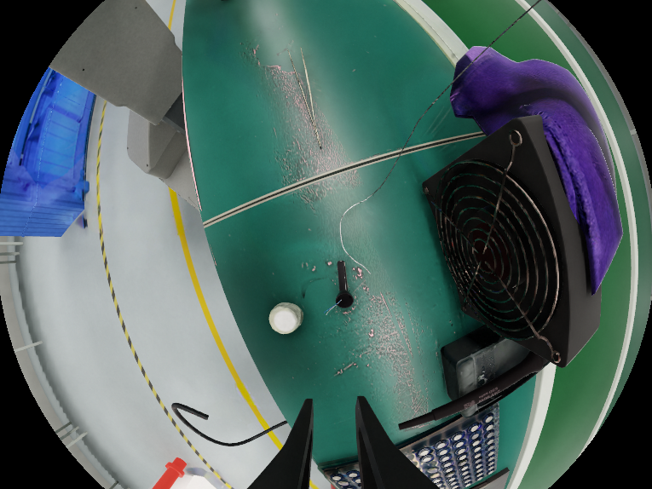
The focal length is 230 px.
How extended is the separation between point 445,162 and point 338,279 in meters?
0.138

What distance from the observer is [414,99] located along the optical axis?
0.569 feet

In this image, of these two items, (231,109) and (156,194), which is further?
(156,194)

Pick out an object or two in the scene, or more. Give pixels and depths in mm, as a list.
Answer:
- black cord [181,418]: 138 mm
- clear plastic tray [445,430]: 167 mm
- white short cylinder [289,322]: 167 mm
- black fume fan [513,169]: 71 mm

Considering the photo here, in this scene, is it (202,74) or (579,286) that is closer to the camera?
(579,286)

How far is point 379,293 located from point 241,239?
0.122 m

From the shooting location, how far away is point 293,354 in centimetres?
18.0

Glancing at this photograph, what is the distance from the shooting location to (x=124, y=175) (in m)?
0.971

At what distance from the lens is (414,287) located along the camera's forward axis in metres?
0.175

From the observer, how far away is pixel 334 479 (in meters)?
0.163

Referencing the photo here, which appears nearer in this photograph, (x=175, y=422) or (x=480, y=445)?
(x=480, y=445)

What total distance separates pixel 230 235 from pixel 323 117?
130 millimetres

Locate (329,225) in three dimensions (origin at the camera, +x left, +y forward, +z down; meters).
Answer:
(-0.003, 0.178, -0.015)

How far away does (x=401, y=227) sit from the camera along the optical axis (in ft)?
0.576

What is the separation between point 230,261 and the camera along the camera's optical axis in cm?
18.2

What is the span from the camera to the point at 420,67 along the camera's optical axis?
0.565 feet

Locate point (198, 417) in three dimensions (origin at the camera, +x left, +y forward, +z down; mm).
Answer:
(794, 963, 1077)

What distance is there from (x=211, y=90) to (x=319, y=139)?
141 mm
